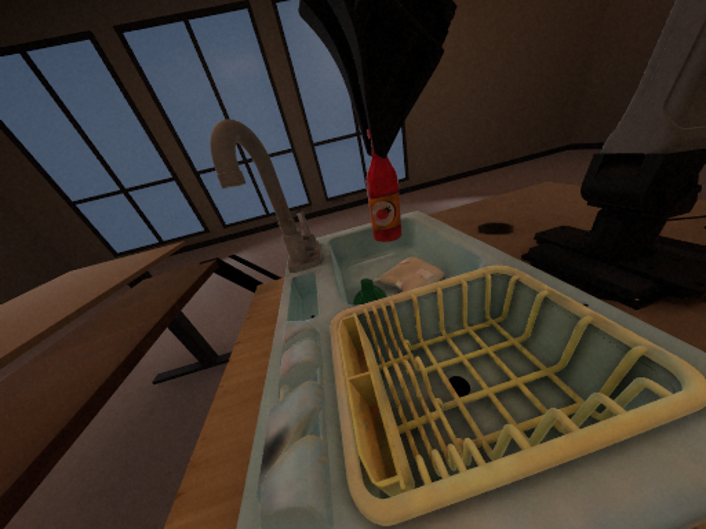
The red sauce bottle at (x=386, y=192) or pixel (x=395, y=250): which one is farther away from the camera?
Pixel (x=395, y=250) is farther.
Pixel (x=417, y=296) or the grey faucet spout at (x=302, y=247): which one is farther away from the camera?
The grey faucet spout at (x=302, y=247) is farther.
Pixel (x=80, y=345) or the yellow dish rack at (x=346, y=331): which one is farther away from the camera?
Pixel (x=80, y=345) is farther.
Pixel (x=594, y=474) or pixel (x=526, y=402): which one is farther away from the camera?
Pixel (x=526, y=402) is farther.
